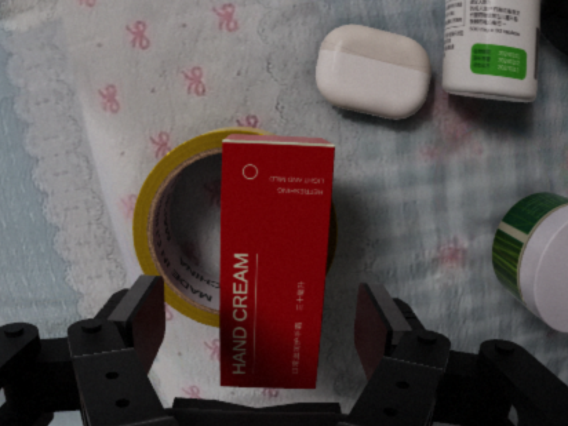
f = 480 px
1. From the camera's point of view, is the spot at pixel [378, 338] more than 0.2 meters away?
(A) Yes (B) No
B
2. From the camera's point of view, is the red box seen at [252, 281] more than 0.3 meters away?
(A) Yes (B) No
B
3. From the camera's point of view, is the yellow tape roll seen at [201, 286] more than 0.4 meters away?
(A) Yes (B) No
B
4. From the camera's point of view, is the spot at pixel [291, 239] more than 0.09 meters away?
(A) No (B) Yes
B
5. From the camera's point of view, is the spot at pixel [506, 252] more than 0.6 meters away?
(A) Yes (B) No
B
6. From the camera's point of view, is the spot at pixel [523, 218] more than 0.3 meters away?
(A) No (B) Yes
A
